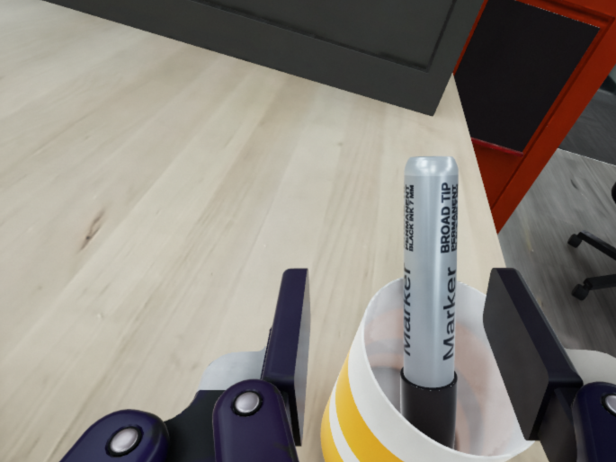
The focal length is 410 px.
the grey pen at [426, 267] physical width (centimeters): 2.0
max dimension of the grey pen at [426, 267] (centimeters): 8.9
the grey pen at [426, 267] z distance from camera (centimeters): 15.3
